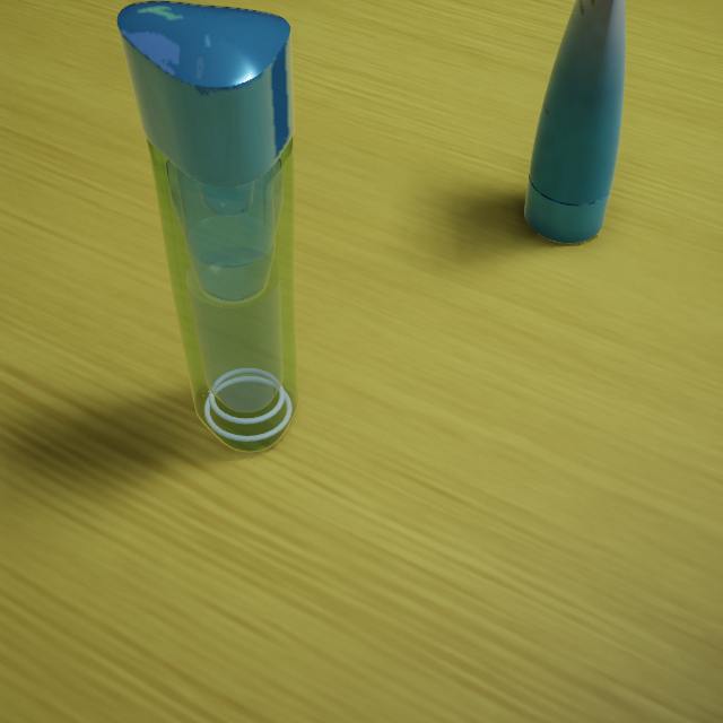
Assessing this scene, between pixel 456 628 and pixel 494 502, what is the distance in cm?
4.7

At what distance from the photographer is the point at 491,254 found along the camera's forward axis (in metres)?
0.41

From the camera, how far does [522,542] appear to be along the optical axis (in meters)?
0.32

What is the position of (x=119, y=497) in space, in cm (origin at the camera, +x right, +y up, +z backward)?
(-7.5, -4.2, -32.5)

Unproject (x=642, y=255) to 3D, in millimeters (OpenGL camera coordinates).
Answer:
(110, 42, -412)

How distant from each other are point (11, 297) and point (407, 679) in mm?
209

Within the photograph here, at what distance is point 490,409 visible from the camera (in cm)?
35.3

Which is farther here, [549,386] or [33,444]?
[549,386]

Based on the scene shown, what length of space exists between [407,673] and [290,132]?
0.484ft

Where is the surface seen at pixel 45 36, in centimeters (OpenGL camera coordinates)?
(-15.9, 16.4, -52.8)

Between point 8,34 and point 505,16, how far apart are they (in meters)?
0.26

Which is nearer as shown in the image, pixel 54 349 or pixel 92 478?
pixel 92 478

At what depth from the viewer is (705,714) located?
0.909 ft

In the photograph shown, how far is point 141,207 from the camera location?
0.43m

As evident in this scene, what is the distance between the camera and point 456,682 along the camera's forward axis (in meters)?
0.28

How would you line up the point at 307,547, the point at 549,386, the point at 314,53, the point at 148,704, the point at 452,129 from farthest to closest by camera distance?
the point at 314,53 > the point at 452,129 > the point at 549,386 > the point at 307,547 > the point at 148,704

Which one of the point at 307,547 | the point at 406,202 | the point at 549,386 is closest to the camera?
the point at 307,547

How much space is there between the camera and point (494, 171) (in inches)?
17.78

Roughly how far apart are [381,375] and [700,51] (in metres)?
0.28

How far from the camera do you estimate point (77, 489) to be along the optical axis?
1.072ft

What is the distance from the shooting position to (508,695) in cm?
28.0

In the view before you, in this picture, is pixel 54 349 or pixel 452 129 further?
pixel 452 129

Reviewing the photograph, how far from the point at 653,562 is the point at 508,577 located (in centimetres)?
4.4
